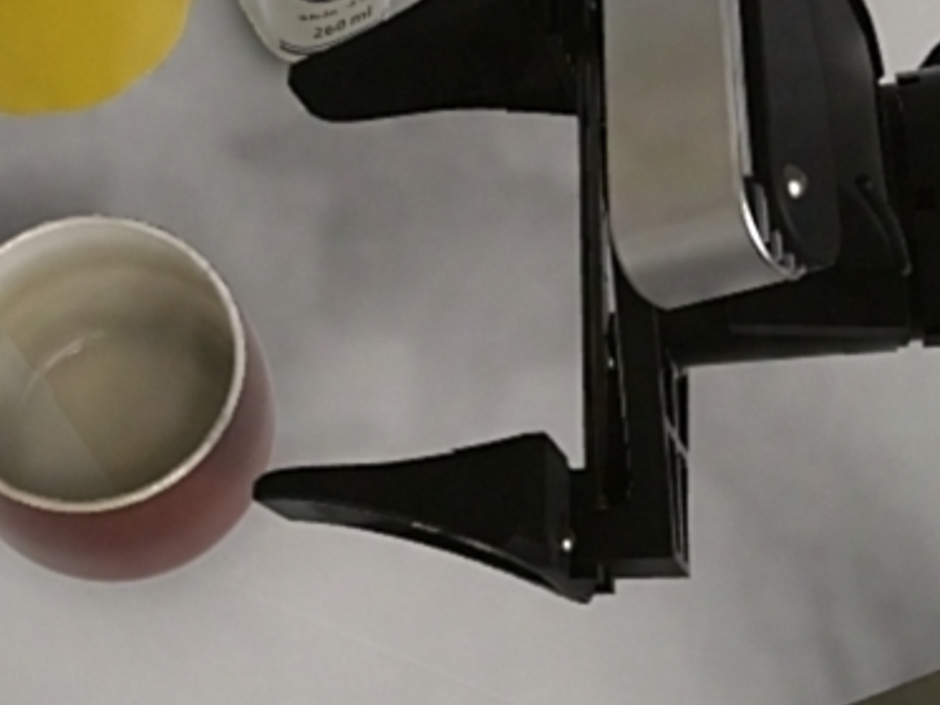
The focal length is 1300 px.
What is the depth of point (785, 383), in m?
0.42
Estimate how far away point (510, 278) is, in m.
0.43
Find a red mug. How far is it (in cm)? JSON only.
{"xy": [129, 451], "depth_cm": 40.0}
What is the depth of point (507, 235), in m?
0.44
